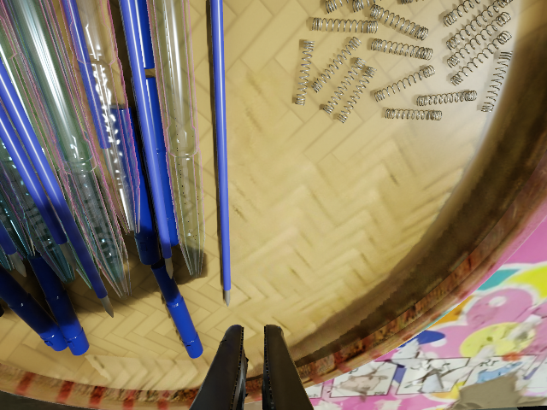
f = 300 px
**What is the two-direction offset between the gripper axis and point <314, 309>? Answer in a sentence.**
Aligning the claw with point <314, 309> in the end effector's frame takes 2.6 cm right and 2.6 cm down.

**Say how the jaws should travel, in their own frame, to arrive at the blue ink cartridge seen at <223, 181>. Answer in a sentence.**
The hand-frame displacement from the fingertips to the blue ink cartridge seen at <223, 181> is 0.9 cm left, 4.2 cm up and 2.9 cm forward.

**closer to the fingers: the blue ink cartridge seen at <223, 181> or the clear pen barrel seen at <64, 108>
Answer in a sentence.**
Considering the blue ink cartridge seen at <223, 181> and the clear pen barrel seen at <64, 108>, the one nearest the gripper tips turns out to be the blue ink cartridge.

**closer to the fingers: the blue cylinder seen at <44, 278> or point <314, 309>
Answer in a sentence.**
Considering the blue cylinder seen at <44, 278> and point <314, 309>, the one nearest the gripper tips turns out to be point <314, 309>.

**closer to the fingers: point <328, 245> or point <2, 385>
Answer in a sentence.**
Considering point <328, 245> and point <2, 385>, the one nearest the gripper tips turns out to be point <328, 245>.

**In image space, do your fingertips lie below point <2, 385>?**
No.

